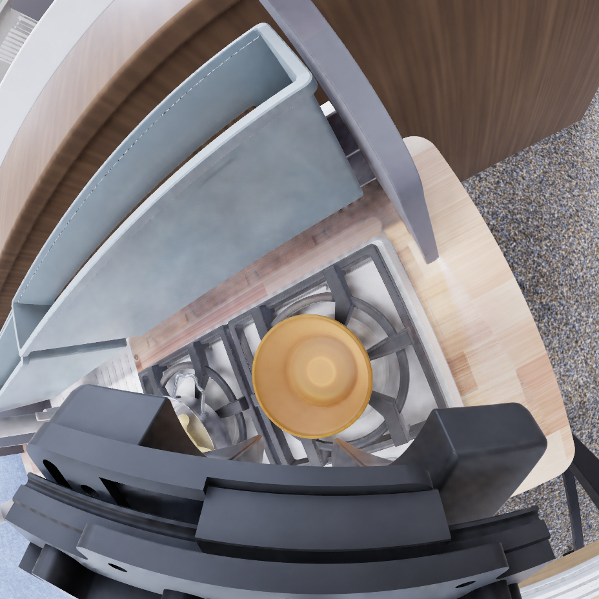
Prompt: Say which is more distant from the camera: the point at (x=113, y=257) or the point at (x=179, y=182).
Response: point at (x=113, y=257)

Prompt: How much distance separates the camera from the point at (x=353, y=87), in mm? Digits only.
Response: 83

Prompt: Relative to the point at (x=263, y=154), how far back does the point at (x=17, y=459) sit, in mm? Digits only.
Response: 482

Prompt: Which is nearer in depth, the point at (x=378, y=458) or the point at (x=560, y=213)?
Response: point at (x=378, y=458)

Prompt: What's the 3D distance the point at (x=378, y=458) to the point at (x=263, y=154), in mm? Digits only.
Response: 117

Prompt: How far is the point at (x=560, y=213) from the point at (x=113, y=257), in mm? Digits only.
Response: 850

